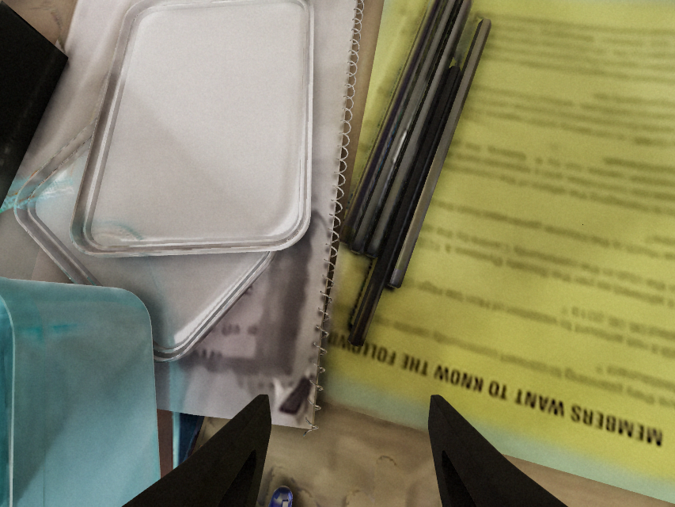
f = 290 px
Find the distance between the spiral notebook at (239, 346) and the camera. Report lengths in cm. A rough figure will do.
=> It's about 15 centimetres away.
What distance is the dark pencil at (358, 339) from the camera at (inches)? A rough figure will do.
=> It's roughly 6 inches from the lens.
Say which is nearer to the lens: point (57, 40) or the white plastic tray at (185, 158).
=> The white plastic tray at (185, 158), by the look of it.
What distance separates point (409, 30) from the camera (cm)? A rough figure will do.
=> 19 centimetres, roughly.
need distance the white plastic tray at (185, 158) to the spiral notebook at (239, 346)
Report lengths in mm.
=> roughly 109 millimetres
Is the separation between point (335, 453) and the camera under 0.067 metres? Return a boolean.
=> False
